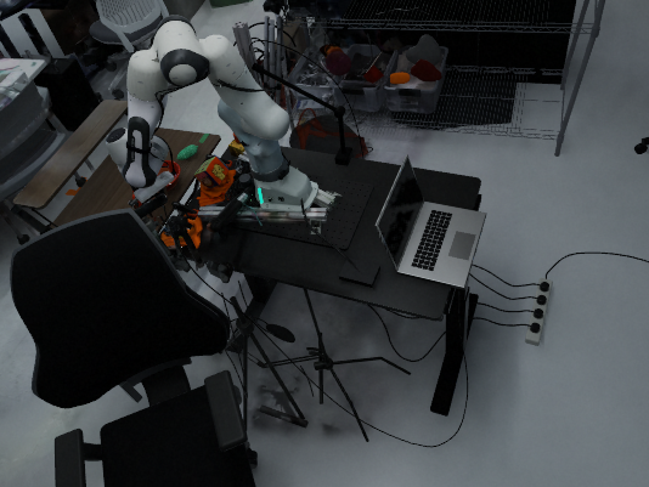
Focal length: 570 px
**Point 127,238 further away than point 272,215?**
no

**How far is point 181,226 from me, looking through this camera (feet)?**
approximately 6 feet

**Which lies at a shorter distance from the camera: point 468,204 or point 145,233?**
point 145,233

